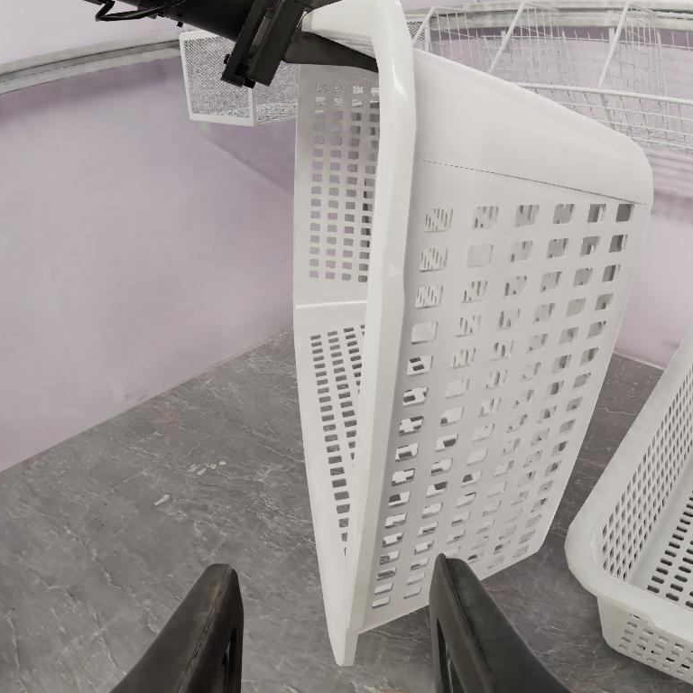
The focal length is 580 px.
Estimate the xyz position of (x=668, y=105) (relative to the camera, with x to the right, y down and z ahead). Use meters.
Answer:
(0.322, -0.239, 0.485)

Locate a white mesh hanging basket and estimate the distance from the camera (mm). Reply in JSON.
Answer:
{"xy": [254, 111], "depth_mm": 512}

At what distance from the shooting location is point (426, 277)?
0.477ft

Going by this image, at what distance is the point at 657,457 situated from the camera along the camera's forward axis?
0.371 metres

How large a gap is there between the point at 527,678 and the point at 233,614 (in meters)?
0.051

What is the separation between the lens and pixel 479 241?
0.146 m

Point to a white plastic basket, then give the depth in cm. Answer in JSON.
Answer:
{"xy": [420, 232], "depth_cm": 13.9}

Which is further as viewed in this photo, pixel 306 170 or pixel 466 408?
pixel 306 170

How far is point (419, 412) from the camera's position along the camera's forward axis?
168 millimetres

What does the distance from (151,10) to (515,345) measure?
232 millimetres

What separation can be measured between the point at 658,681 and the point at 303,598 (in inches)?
9.86

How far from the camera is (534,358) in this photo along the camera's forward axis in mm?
176

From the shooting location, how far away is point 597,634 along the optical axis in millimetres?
331

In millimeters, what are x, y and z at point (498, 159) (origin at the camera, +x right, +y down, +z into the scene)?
(38, -47, 138)

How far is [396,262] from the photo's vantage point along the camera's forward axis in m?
0.126

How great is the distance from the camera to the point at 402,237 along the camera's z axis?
0.124 metres

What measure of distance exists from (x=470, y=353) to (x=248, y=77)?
0.208m

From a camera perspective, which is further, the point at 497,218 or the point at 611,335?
the point at 611,335

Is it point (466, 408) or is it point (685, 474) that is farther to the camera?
point (685, 474)
